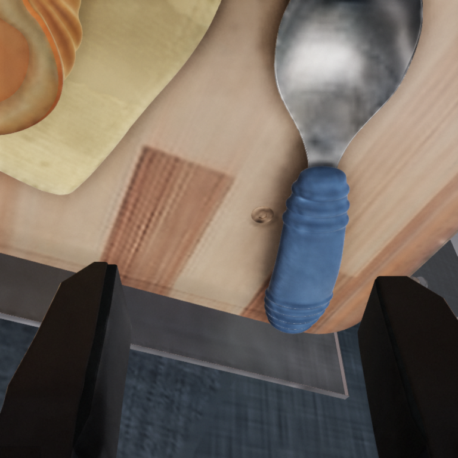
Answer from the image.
The approach depth from the fingertips to the spot at pixel (175, 99) is about 0.05m.
From the fingertips, the nearer of the spot at pixel (30, 172) and the spot at pixel (245, 183) is the spot at pixel (245, 183).
To grasp the spoon located at (344, 54), the jaws have to slide right.
Along the camera's viewing axis, the spoon located at (344, 54) is 0.12m out.
To grasp the spot at pixel (175, 99), the jaws have to slide left.
